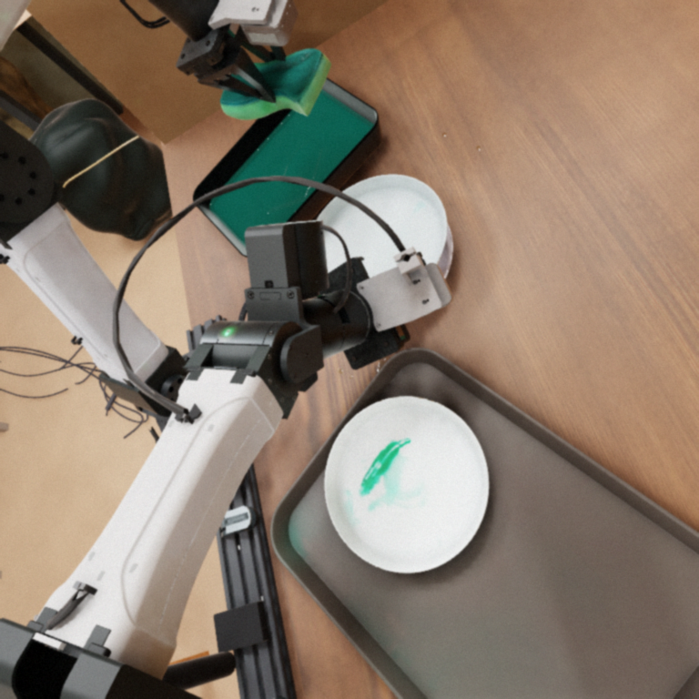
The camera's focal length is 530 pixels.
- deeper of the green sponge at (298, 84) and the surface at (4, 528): surface at (4, 528)
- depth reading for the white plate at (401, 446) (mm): 604
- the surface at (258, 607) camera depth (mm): 595
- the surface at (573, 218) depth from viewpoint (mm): 609
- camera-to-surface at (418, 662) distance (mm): 539
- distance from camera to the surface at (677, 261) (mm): 552
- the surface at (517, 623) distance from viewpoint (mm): 514
